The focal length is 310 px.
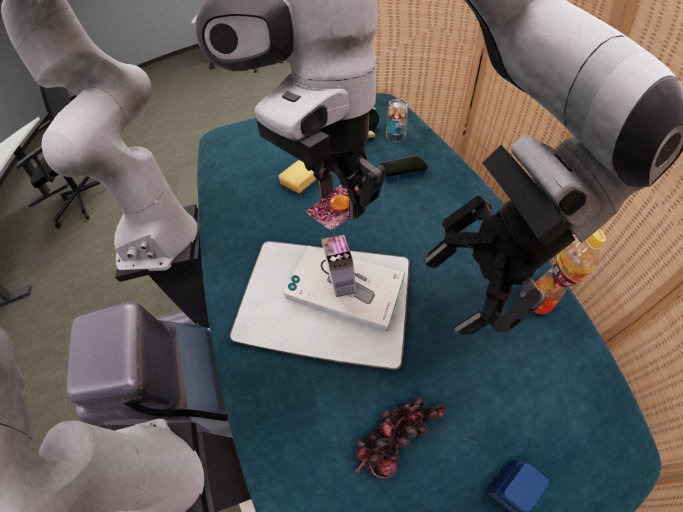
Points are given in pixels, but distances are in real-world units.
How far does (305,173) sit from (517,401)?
654 mm

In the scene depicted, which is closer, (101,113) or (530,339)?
(101,113)

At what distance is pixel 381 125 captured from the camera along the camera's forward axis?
0.897 metres

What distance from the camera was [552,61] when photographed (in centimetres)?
15.1

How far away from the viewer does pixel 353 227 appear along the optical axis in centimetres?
66.0

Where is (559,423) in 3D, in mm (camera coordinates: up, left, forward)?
(-290, -377, 394)

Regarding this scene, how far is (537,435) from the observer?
39.0 centimetres

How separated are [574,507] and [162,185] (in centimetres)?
95.5

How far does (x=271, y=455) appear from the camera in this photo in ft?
1.322

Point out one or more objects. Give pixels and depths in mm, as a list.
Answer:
- small blue block (517, 487): 303 mm
- box (345, 285): 506 mm
- pink patterned card (331, 223): 438 mm
- clear plastic jar (395, 136): 823 mm

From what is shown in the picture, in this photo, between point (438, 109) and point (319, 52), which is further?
point (438, 109)

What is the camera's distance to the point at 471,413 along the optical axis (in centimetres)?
42.8

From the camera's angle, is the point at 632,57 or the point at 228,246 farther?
the point at 228,246

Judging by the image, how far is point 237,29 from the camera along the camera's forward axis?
212mm

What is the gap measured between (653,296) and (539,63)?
0.813m

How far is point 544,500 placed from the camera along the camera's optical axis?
0.320m

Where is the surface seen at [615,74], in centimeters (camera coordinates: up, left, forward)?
(10.9, -16.5, 11.3)

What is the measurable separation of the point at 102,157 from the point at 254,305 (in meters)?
0.369
